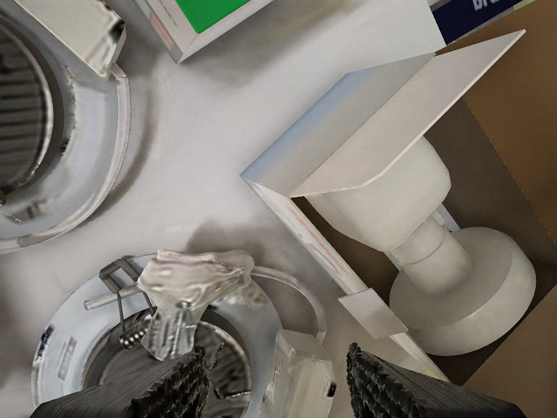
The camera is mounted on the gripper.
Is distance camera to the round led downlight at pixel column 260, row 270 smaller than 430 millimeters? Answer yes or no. Yes
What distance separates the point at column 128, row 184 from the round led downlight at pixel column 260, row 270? 73 millimeters
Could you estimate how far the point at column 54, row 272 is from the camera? 204 millimeters
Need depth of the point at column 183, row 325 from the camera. 191 millimeters
